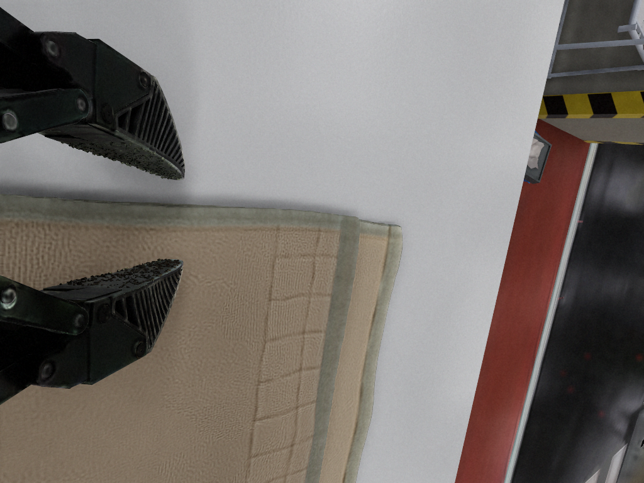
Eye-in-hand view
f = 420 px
(1) Depth to pixel x=0, y=222, please. [inches]
Solution: 7.0 in
(2) distance from pixel x=417, y=116 to pixel x=0, y=222 (inches)?
Solution: 10.9 in
(3) Which is nearer to the camera, would you say: pixel x=236, y=75 or pixel x=417, y=116?
Solution: pixel x=236, y=75
(4) Tell me the distance from the viewpoint to pixel x=163, y=291. [inches]
Solution: 6.8 in
(5) please estimate depth for pixel x=218, y=144
[inches]
Solution: 9.4 in
